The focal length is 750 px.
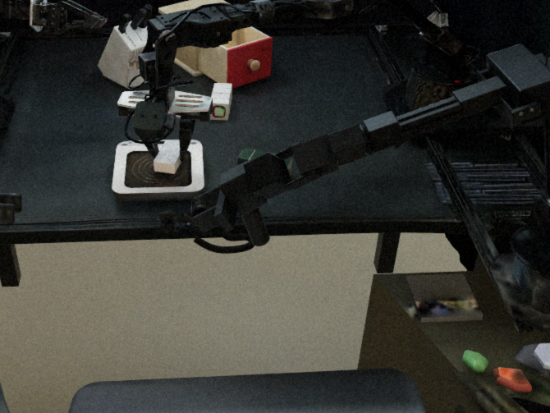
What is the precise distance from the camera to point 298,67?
1.685m

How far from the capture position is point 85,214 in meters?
1.217

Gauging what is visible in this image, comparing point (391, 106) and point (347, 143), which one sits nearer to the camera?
point (347, 143)

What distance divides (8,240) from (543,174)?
920mm

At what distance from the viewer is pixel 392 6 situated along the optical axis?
1.305 meters

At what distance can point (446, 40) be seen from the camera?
1371 mm

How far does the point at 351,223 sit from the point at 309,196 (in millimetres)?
93

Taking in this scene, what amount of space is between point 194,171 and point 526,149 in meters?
0.615

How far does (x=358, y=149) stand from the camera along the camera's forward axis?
0.871 metres

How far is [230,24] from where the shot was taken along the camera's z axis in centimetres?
112.7

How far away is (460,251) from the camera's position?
76.82 inches

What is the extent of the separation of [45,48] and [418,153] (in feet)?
2.952

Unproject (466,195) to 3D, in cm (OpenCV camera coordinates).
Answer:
(32.1, -1.9, 128.3)

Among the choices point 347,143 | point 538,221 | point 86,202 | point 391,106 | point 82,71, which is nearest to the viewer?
point 347,143

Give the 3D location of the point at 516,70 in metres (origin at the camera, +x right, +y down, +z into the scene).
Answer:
(0.273, -0.155, 0.870)

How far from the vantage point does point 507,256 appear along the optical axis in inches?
45.07

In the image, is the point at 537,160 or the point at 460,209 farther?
the point at 537,160
